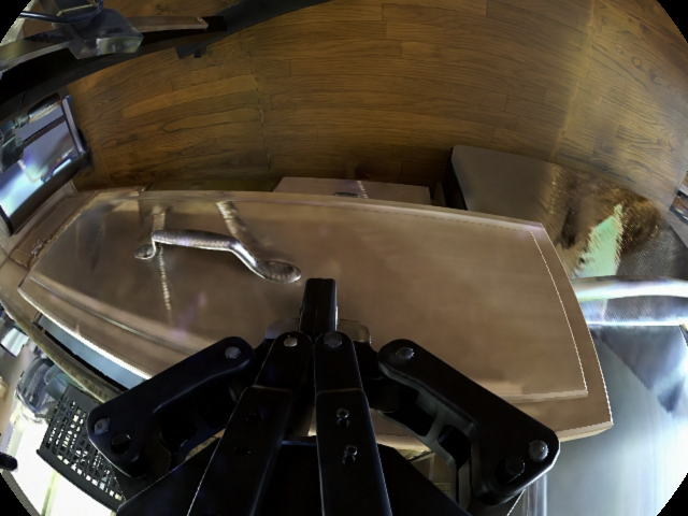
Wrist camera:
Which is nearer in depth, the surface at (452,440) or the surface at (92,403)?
the surface at (452,440)

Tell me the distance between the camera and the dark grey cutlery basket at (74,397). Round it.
The camera is 0.25 metres from the dark grey cutlery basket at (74,397).

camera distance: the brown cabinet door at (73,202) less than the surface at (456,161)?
No.

